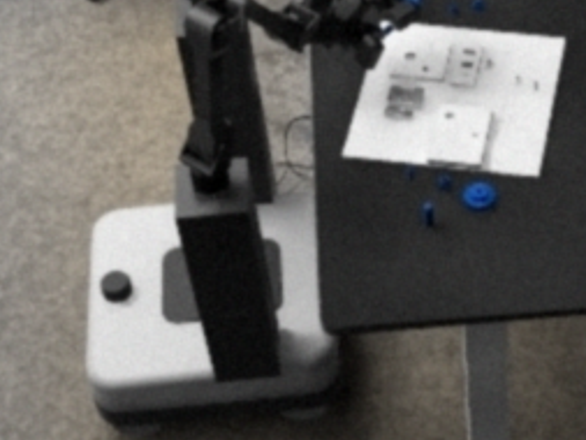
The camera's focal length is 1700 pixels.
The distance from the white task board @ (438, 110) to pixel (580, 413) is eighty-six centimetres.
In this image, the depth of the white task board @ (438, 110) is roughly three hundred thirty-four centimetres.
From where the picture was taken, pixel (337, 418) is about three hundred eighty-four centimetres away.
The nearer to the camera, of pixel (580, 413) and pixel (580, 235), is pixel (580, 235).
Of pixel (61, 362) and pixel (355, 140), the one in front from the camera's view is pixel (355, 140).
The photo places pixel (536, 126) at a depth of three hundred thirty centimetres.
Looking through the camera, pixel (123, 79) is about four hundred sixty-three centimetres away.
